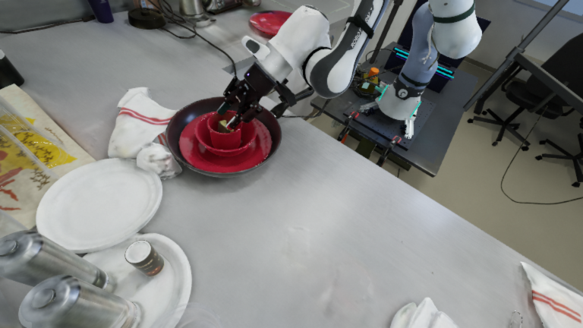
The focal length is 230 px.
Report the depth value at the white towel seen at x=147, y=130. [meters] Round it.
0.61 meters
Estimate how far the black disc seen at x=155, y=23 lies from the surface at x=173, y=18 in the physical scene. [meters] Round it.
0.12 meters
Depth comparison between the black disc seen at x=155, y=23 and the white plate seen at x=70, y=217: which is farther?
the black disc
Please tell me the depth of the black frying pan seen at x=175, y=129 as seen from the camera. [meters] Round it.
0.66 meters
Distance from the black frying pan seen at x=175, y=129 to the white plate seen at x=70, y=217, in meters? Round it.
0.30 meters
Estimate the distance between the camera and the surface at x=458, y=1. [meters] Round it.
0.65 meters
